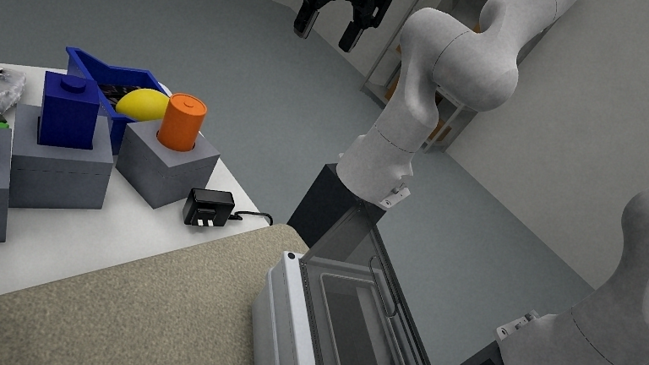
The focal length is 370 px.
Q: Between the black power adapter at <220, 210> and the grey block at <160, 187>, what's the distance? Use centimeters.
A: 8.4cm
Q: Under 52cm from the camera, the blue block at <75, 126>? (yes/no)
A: yes
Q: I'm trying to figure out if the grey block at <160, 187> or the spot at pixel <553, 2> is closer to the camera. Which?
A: the grey block at <160, 187>
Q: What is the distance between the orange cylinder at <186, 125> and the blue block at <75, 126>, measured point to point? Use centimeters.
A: 12.2cm
